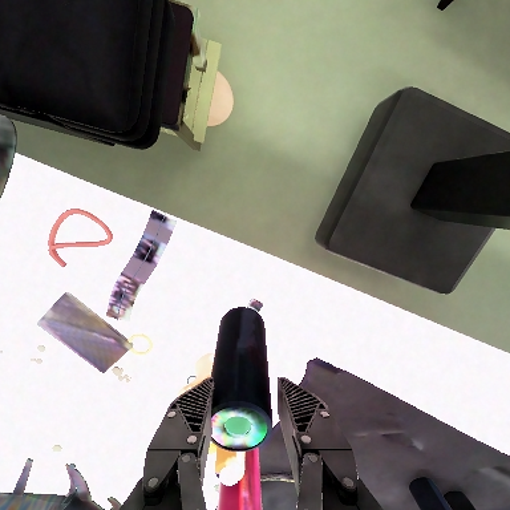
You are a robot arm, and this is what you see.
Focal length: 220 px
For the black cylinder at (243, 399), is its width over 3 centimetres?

yes

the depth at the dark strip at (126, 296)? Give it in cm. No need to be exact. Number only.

37

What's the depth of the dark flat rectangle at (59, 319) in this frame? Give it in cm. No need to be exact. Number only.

37

